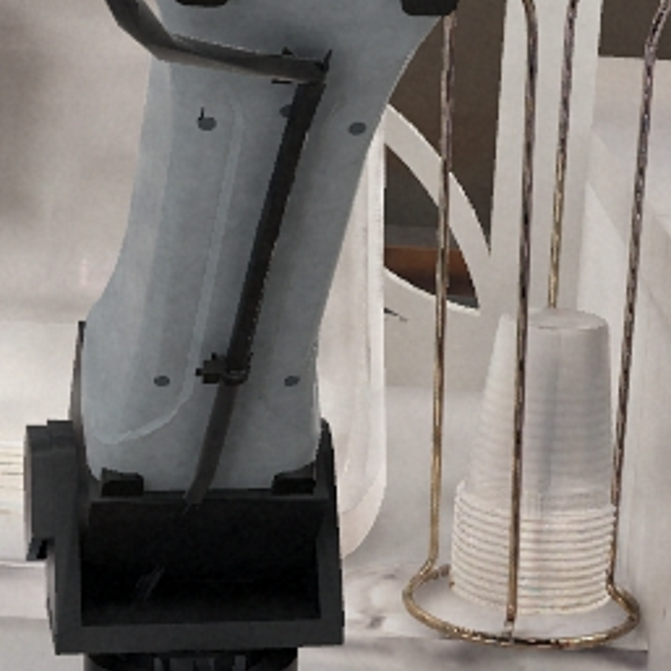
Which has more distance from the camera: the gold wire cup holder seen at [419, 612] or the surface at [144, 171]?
gold wire cup holder seen at [419, 612]
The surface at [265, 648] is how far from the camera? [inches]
23.8
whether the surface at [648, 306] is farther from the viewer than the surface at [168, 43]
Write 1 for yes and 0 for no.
1
